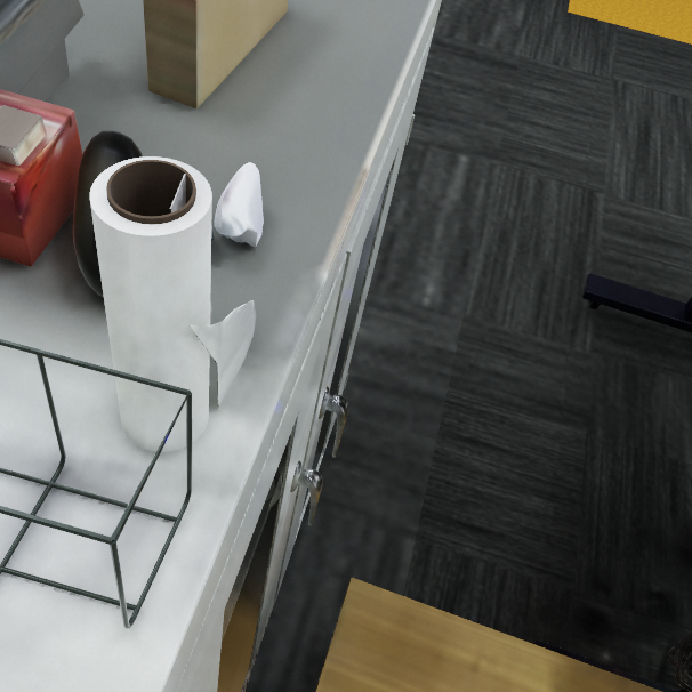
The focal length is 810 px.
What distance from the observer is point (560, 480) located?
172.9cm

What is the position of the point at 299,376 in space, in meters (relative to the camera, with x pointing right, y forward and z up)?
(-0.037, 0.644, -0.024)

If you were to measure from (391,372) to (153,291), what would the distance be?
4.794ft

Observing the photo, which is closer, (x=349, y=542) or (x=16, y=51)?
(x=16, y=51)

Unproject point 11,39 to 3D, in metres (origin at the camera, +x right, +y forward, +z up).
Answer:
(-0.262, 0.620, 0.240)

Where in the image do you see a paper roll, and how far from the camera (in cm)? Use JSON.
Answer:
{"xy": [141, 248], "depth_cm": 36.3}

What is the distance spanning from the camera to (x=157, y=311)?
398mm

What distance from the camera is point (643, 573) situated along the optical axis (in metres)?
1.63

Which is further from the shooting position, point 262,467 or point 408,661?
point 408,661

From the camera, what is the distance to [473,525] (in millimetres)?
1631

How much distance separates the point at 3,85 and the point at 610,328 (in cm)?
167.7

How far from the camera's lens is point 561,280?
2.10 metres

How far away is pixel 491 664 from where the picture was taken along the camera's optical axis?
1206 mm

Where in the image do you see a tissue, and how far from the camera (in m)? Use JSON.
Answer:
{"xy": [241, 211], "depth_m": 0.595}

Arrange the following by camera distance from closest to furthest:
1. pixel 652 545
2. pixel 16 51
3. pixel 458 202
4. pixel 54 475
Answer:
pixel 54 475 → pixel 16 51 → pixel 652 545 → pixel 458 202

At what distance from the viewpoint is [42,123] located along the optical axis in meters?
0.54

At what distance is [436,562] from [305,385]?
956mm

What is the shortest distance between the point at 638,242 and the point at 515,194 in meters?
0.35

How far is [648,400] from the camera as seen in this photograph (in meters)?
1.90
